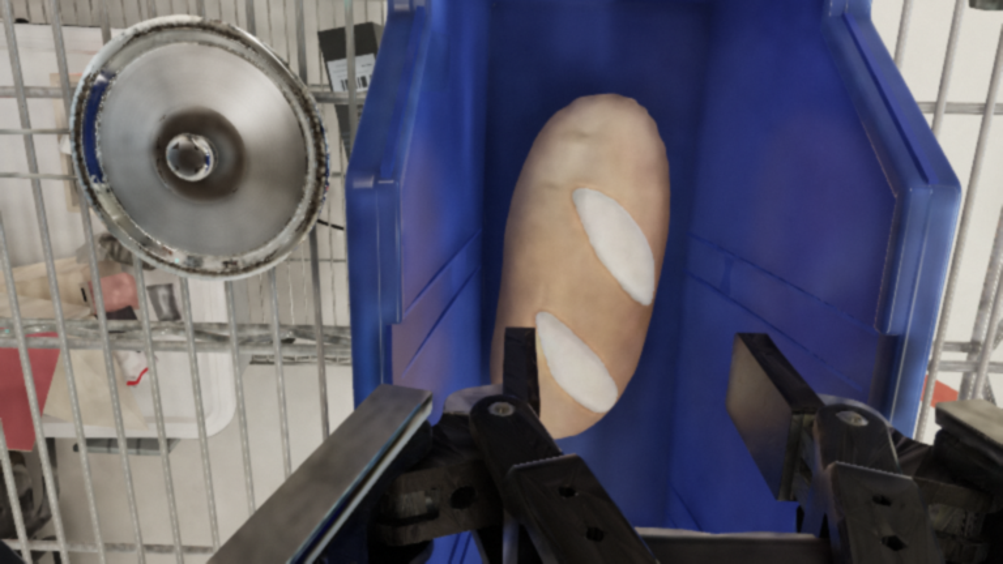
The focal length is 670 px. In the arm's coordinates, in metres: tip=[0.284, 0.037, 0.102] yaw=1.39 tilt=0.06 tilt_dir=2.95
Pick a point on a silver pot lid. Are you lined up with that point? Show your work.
Silver pot lid: pixel (162, 119)
Spot straight below the gripper: (598, 284)
Offset right in the picture ≈ -0.162 m
Offset up in the picture ≈ 0.052 m
Picture right, in the arm's axes = (cos(yaw), sin(yaw)) = (cos(1.39), sin(1.39)) = (0.180, 0.984)
Picture up, in the arm's axes = (-sin(yaw), cos(yaw)) = (-0.984, 0.180)
Move = offset right × picture right + offset up × picture up = -0.162 × (0.180, 0.984) + 0.052 × (-0.984, 0.180) = (-0.080, -0.150) m
Target = tip + move = (0.284, 0.037) + (-0.080, -0.150) = (0.204, -0.113) m
Distance to move = √((-0.080)² + (-0.150)²) = 0.170 m
Lined up (within 0.02 m)? 0.170 ≥ 0.02, so no
